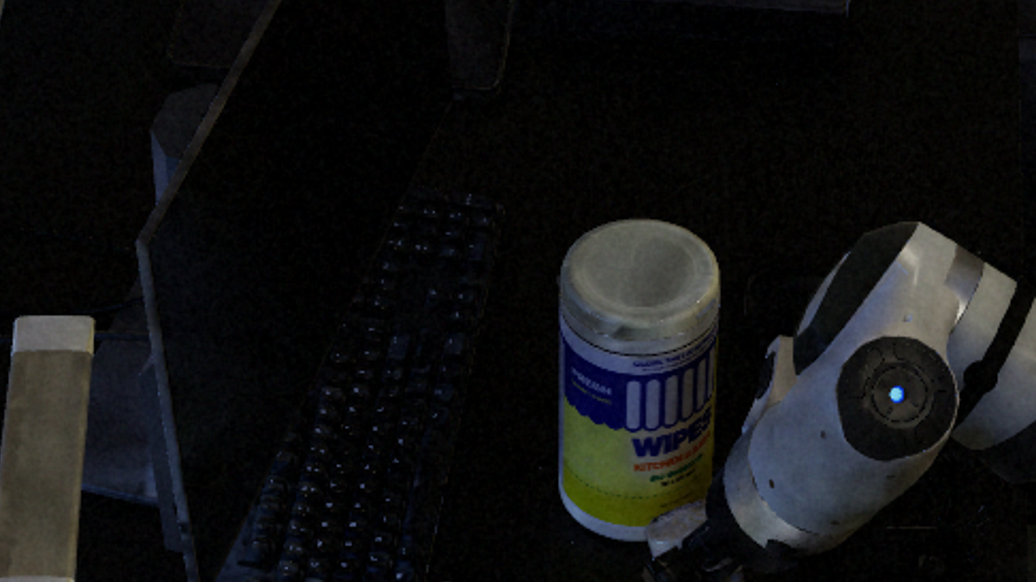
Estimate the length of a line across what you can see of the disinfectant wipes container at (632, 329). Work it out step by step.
True span ≈ 23.0 cm
Edges: (638, 219), (638, 541)
Span in the image = 541 - 219 = 322 px
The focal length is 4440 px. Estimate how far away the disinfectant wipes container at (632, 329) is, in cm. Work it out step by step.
Distance = focal length * true span / span in the image = 4440 * 23.0 / 322 = 317.1 cm
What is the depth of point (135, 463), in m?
3.12
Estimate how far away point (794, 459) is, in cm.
252.0
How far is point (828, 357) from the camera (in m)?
2.51
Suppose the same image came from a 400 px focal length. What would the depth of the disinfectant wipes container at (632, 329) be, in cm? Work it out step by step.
Distance = focal length * true span / span in the image = 400 * 23.0 / 322 = 28.6 cm
